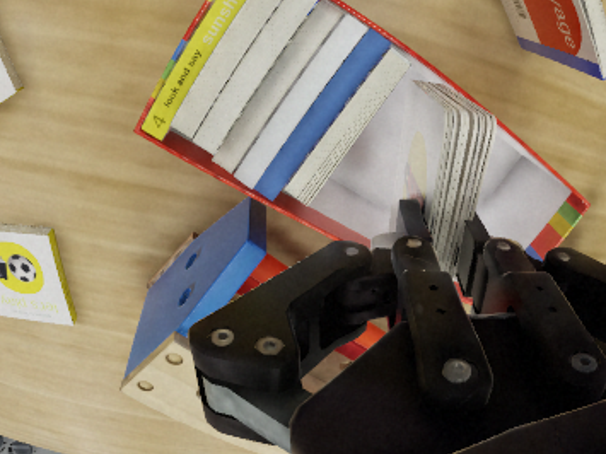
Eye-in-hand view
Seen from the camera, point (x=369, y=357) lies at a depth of 8.5 cm.
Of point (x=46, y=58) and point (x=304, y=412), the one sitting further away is point (x=46, y=58).
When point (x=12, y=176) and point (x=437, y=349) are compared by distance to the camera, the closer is point (x=437, y=349).
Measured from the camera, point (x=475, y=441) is 6.3 cm away.
